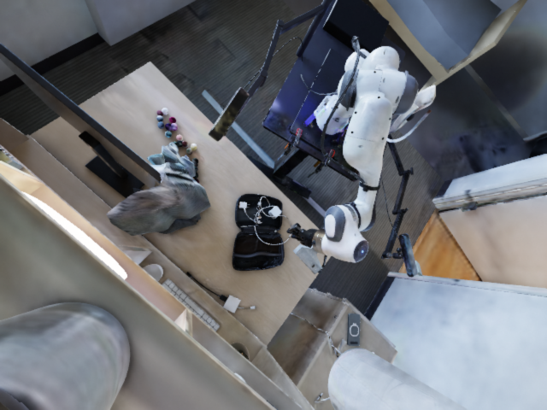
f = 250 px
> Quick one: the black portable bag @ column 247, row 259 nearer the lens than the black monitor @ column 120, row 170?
No.
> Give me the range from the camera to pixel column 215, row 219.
About 1.064m.
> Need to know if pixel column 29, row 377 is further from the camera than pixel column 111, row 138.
No.
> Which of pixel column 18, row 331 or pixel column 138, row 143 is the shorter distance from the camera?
Pixel column 18, row 331.
